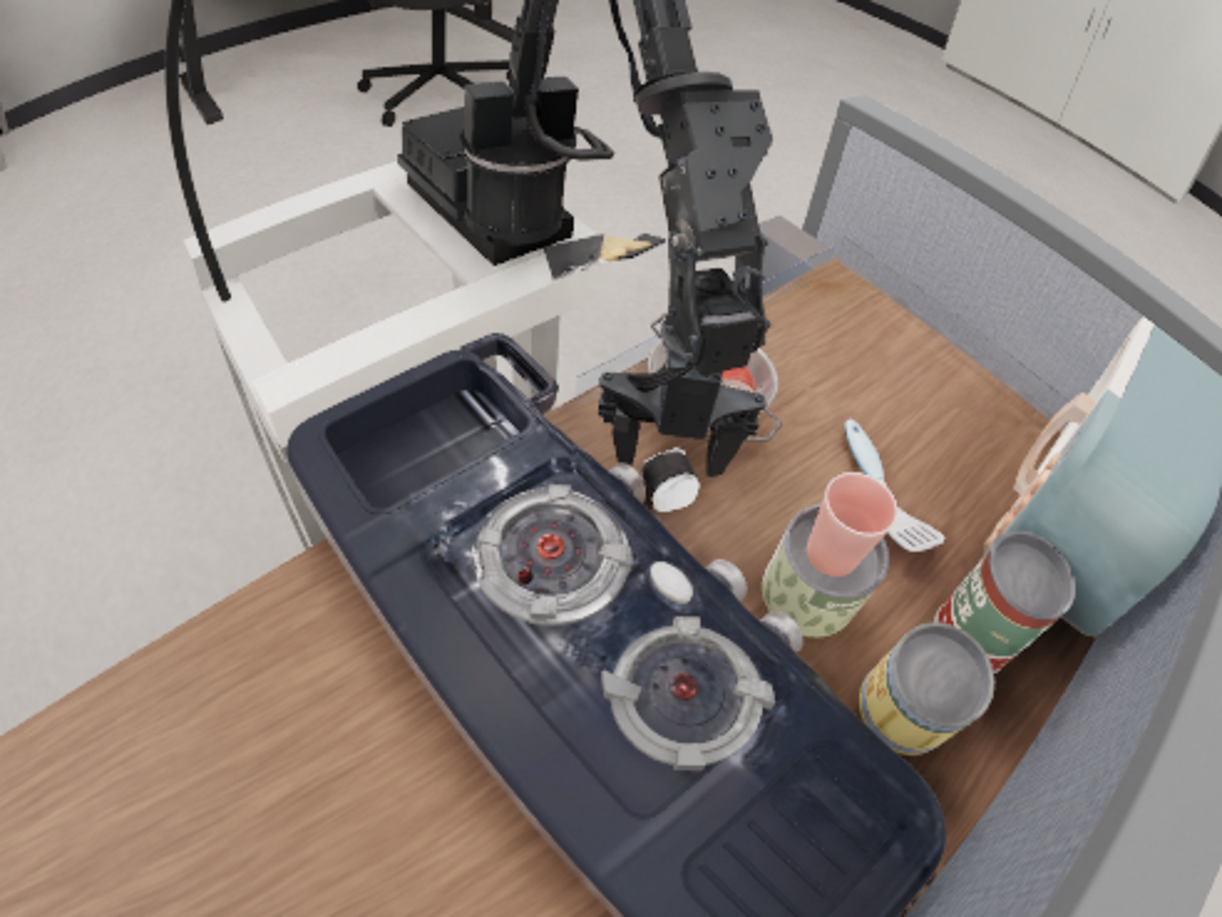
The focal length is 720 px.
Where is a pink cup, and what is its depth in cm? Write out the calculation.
Position in the image: (860, 525)
Edges: (810, 561), (881, 482)
Apparent span = sqrt((881 - 810)**2 + (561 - 482)**2) = 106 px
True span ~ 6.1 cm
Depth = focal length * true span / apparent span = 720 * 6.1 / 106 = 41.4 cm
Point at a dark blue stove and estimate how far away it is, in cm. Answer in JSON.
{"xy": [666, 687], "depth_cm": 34.6}
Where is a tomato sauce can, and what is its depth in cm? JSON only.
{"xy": [1007, 625], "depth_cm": 37.7}
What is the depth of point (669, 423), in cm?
39.9
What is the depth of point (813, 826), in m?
0.309
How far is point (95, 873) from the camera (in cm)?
24.9
